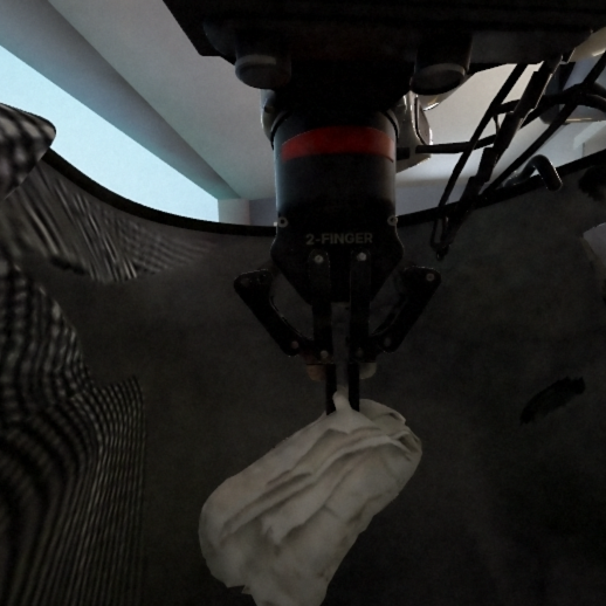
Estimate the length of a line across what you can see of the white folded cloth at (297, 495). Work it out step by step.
True size ≈ 6.8 cm
Edge pixels: (251, 464), (357, 536)
Size in the image = √((357 - 251)² + (536 - 464)²) = 128 px
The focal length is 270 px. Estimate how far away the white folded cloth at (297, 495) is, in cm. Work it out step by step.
Distance = focal length · true size / size in the image = 270 · 6.8 / 128 = 14.3 cm
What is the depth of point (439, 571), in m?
0.244
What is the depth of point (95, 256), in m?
0.148
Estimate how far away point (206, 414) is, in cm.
27.1
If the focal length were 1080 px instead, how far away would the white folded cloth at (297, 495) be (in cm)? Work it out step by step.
Distance = focal length · true size / size in the image = 1080 · 6.8 / 128 = 57.4 cm
